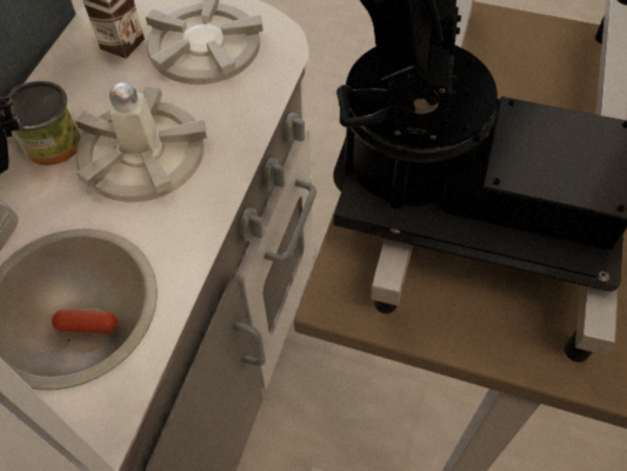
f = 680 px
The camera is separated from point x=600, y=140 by 46.8 centimetres.
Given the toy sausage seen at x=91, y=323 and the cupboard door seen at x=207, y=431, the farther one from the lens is the cupboard door.
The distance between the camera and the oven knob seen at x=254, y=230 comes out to 72.2 centimetres.
